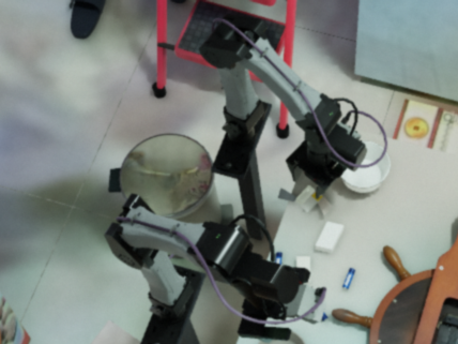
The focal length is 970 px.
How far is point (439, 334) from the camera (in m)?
2.04
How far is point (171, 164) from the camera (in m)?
2.58
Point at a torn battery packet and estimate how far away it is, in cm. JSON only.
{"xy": [308, 200], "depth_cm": 222.5}
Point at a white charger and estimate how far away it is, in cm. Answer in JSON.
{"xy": [330, 243], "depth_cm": 215.9}
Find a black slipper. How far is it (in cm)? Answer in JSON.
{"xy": [80, 29], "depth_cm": 308.1}
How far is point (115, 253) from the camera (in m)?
1.77
